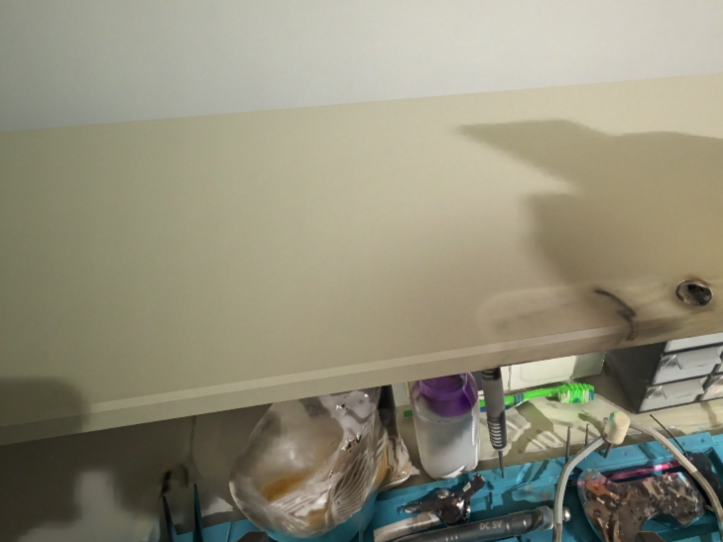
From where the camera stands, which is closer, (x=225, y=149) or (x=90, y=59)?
(x=225, y=149)

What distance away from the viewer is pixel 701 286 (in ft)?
0.47

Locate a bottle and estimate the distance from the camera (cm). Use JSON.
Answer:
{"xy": [451, 460], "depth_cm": 28.6}

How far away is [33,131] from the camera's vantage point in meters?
0.40

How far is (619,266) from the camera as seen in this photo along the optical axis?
167 mm

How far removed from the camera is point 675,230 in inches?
7.00

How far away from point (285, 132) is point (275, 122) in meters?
0.02

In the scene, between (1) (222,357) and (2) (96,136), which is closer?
(1) (222,357)

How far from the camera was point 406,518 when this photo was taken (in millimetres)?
295

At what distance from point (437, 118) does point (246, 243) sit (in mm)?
177

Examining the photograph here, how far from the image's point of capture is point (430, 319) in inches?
6.45

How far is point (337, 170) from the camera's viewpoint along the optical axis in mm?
276

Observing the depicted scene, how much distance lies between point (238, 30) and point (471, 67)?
0.18 metres

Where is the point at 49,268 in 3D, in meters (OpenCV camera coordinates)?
(-0.130, 0.000, 0.236)

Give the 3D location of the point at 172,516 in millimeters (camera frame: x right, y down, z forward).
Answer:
(-122, 171, 343)

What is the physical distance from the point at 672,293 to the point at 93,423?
208 millimetres

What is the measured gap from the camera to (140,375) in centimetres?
17.1

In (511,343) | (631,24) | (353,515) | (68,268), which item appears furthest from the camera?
(631,24)
